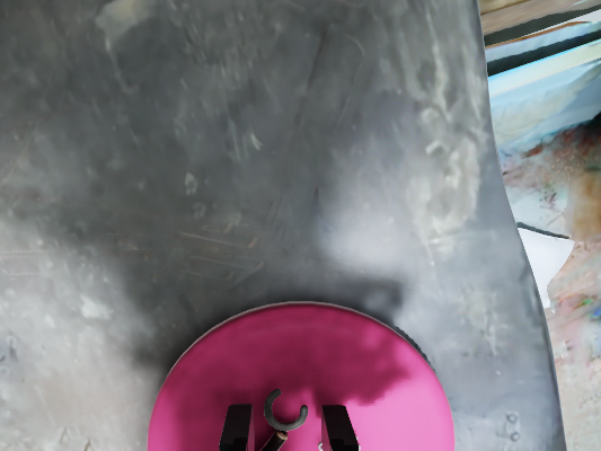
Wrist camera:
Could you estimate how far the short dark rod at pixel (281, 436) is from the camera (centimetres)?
Roughly 12.1 cm.
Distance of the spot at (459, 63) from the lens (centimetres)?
Roughly 12.0 cm.
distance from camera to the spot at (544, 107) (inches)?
Roughly 7.9 in.
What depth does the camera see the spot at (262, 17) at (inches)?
Roughly 4.4 in.
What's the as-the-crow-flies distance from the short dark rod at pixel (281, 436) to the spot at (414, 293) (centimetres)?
Roughly 7.4 cm.
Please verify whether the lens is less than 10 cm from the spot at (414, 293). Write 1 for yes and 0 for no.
0
